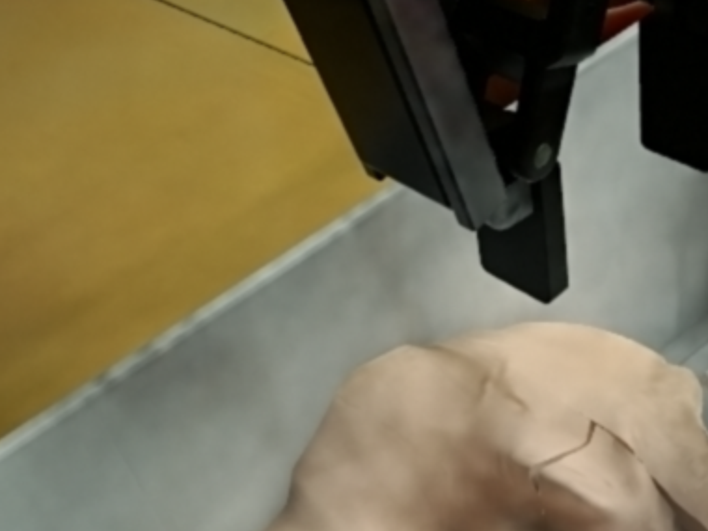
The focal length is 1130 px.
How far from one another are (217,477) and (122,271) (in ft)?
0.951

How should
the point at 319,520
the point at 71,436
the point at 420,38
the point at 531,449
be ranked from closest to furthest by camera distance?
1. the point at 420,38
2. the point at 71,436
3. the point at 531,449
4. the point at 319,520

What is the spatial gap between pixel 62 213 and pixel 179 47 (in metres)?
0.190

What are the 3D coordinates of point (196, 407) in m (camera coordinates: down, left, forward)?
(0.044, 0.049, 0.352)

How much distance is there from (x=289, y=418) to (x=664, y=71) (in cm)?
17.3

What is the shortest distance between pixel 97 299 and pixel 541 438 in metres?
0.338

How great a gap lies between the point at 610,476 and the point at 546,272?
12.1cm

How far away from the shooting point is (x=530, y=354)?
385mm

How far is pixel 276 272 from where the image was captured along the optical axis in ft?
1.150

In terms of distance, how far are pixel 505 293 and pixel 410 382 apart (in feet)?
0.193

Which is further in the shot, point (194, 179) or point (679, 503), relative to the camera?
point (194, 179)

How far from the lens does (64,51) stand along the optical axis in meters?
0.864

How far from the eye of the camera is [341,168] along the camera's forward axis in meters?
0.668

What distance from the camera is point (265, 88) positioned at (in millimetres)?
757

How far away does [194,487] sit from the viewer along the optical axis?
14.39 inches

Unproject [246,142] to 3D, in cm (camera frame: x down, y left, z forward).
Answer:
(-7.7, 6.7, 71.1)

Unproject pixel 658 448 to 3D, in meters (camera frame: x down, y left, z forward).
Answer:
(0.056, -0.093, 0.347)

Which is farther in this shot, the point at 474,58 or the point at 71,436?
the point at 71,436

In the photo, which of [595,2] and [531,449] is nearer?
[595,2]

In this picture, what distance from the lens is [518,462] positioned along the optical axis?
34.7 centimetres

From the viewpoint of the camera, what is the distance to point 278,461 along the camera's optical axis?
1.260ft

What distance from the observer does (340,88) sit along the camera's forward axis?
0.690 feet

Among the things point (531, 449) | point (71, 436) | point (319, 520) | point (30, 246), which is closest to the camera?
point (71, 436)
